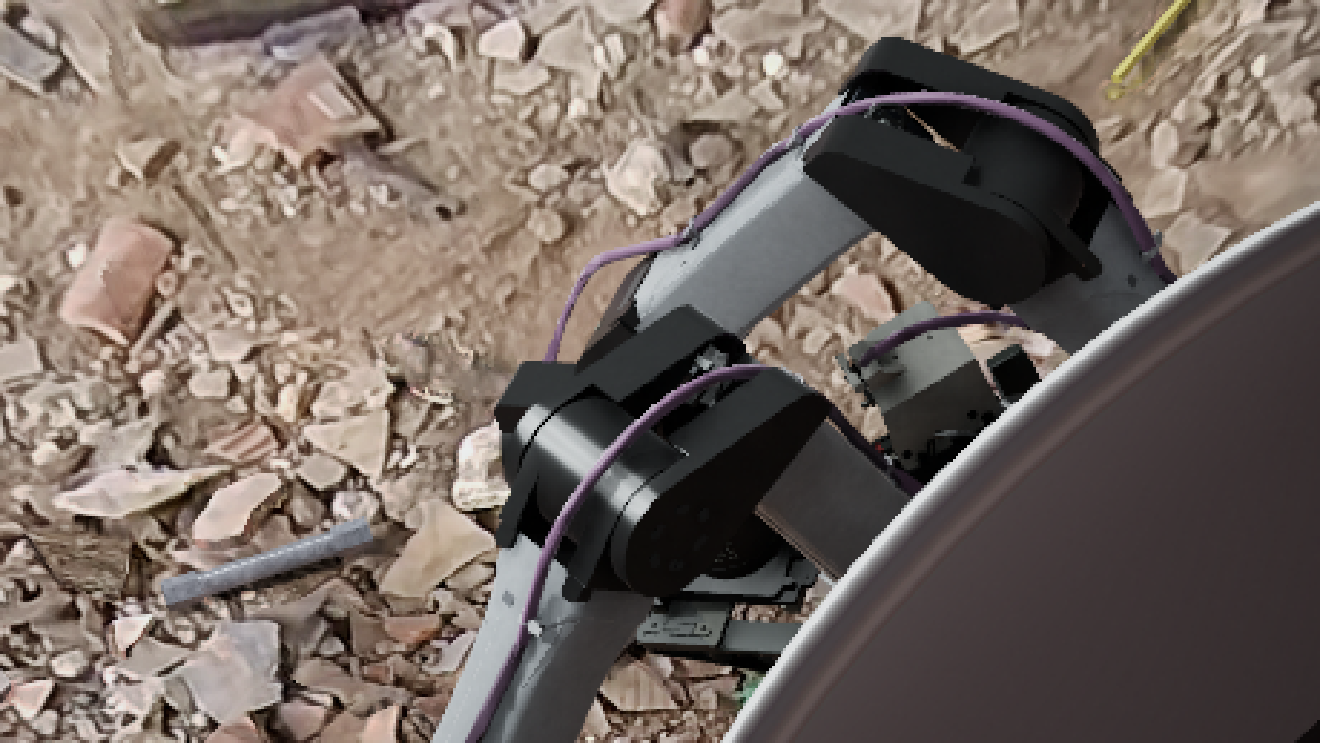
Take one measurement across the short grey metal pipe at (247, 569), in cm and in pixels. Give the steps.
True size ≈ 12.8 cm
Endpoints: (163, 597), (369, 530)
Size in pixels = √((369 - 163)² + (597 - 530)²) = 217 px
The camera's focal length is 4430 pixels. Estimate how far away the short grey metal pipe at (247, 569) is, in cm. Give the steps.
Distance from the camera = focal length · true size / size in pixels = 4430 · 12.8 / 217 = 261.3 cm
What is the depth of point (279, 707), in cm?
252.2
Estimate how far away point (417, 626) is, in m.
2.580
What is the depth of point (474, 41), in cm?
296.2
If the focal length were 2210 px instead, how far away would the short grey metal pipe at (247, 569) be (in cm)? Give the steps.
Distance from the camera = focal length · true size / size in pixels = 2210 · 12.8 / 217 = 130.4 cm
